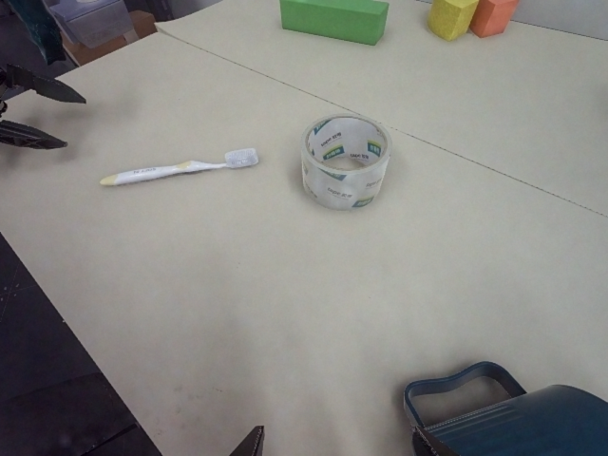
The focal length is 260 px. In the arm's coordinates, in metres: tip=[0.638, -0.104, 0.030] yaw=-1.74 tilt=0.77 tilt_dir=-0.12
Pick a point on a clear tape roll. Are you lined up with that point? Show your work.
Clear tape roll: at (318, 140)
Spot straight below the gripper: (328, 413)
Error right in the image: about 0.000 m
Error up in the image: about 0.250 m
Image right, in the arm's axes = (cos(yaw), sin(yaw)) = (cos(-1.74), sin(-1.74)) = (-0.168, -0.986)
Image up, in the arm's axes = (-sin(yaw), cos(yaw)) = (0.986, -0.168)
Move = error right * image right + error up * image up = 0.000 * (-0.168, -0.986) + 0.250 * (0.986, -0.168) = (0.246, -0.042) m
New position = tip + move = (0.638, -0.104) + (0.246, -0.042) = (0.884, -0.146) m
Length of the move = sqrt(0.246^2 + (-0.042)^2) = 0.250 m
Lined up (within 0.02 m)? 0.250 >= 0.02, so no
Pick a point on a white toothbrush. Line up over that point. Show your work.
White toothbrush: at (244, 160)
Spot straight below the gripper: (328, 413)
Error right in the image: about -0.088 m
Error up in the image: about 0.246 m
Image right, in the arm's axes = (cos(yaw), sin(yaw)) = (cos(-1.74), sin(-1.74)) = (-0.168, -0.986)
Image up, in the arm's axes = (-sin(yaw), cos(yaw)) = (0.986, -0.168)
Move = error right * image right + error up * image up = -0.088 * (-0.168, -0.986) + 0.246 * (0.986, -0.168) = (0.257, 0.045) m
New position = tip + move = (0.638, -0.104) + (0.257, 0.045) = (0.895, -0.059) m
Length of the move = sqrt(0.257^2 + 0.045^2) = 0.261 m
Already lined up (within 0.02 m)? 0.261 >= 0.02, so no
